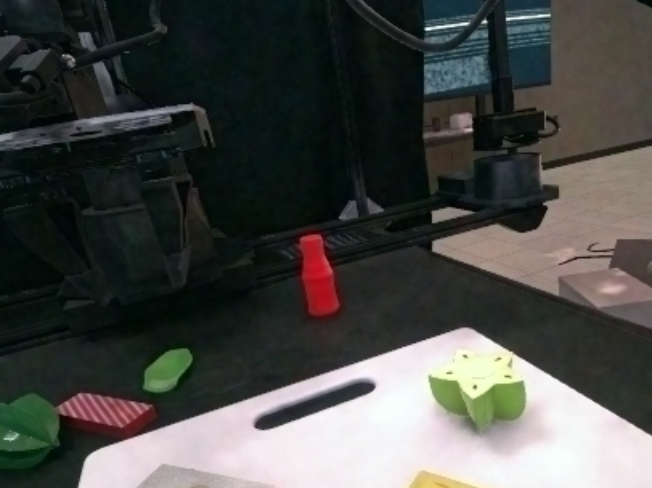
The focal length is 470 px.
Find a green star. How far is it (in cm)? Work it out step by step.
Location: (479, 386)
Edge pixels: (436, 399), (520, 375)
Apparent span = sqrt((520 - 436)^2 + (399 - 375)^2) = 87 px
Actual span ≈ 4.8 cm
Distance = focal length * actual span / apparent span = 470 * 4.8 / 87 = 25.9 cm
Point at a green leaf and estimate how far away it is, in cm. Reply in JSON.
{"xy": [182, 360], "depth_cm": 38.4}
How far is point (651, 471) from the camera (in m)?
0.211
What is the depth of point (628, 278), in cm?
180.3
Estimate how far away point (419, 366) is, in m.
0.324
